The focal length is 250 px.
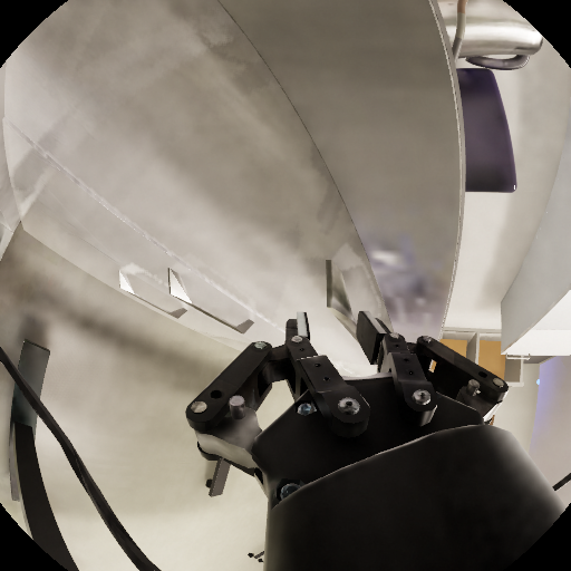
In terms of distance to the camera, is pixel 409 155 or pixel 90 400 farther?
pixel 90 400

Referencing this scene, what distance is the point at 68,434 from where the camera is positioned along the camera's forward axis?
514 mm

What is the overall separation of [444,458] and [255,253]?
0.166m

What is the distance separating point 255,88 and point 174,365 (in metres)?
1.074

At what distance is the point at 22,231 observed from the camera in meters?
0.429

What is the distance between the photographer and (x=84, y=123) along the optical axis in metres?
0.084

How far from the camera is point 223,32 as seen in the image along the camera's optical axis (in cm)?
4.5

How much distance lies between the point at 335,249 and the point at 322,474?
11.9 cm

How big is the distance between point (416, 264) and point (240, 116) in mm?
89

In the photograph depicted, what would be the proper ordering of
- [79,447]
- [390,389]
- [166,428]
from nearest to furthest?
1. [390,389]
2. [79,447]
3. [166,428]

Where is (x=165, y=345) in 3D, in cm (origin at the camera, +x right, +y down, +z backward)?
(-49.1, 24.4, -91.1)

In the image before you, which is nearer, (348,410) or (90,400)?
(348,410)

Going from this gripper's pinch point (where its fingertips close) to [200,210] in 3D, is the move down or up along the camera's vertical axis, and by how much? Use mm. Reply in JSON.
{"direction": "up", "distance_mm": 74}

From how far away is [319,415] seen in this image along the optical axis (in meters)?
0.075

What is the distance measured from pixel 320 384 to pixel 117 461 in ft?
3.681

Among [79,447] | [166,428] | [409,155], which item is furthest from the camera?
[166,428]

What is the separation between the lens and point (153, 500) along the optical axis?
74.2 centimetres

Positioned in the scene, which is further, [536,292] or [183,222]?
[536,292]

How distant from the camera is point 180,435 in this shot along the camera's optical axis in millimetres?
935

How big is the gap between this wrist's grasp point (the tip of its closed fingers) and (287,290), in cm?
7.0

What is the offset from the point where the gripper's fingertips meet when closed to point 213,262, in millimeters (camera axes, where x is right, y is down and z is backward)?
(-97, -47, -48)

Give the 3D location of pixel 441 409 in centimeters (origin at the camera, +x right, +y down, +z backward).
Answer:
(5.7, 4.5, -7.0)

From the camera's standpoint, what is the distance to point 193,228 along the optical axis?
0.168m

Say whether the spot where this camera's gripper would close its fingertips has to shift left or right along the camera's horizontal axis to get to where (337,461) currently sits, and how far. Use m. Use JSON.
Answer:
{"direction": "left", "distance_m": 0.018}

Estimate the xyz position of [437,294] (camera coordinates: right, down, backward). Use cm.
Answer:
(7.3, 0.5, -10.3)

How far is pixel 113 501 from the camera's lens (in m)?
0.577

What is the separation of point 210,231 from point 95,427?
3.165 ft
